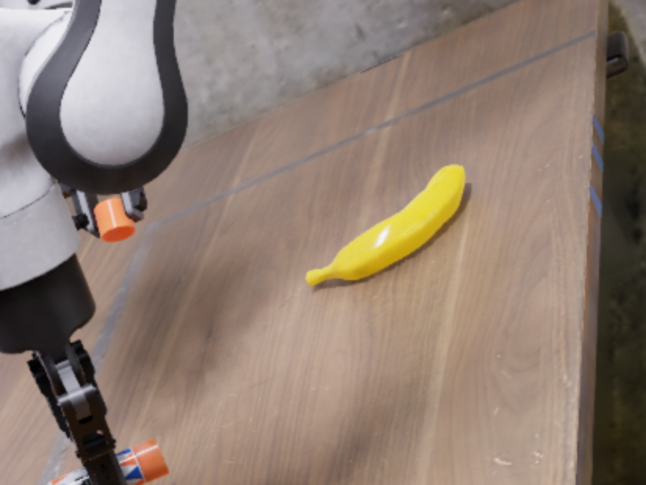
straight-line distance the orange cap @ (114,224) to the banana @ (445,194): 33 centimetres.
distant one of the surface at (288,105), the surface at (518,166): The surface at (288,105).
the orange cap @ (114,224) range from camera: 195 centimetres.
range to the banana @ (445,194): 216 centimetres.
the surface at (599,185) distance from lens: 214 centimetres.
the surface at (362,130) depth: 253 centimetres.
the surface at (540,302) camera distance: 191 centimetres.
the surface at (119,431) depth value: 209 centimetres.
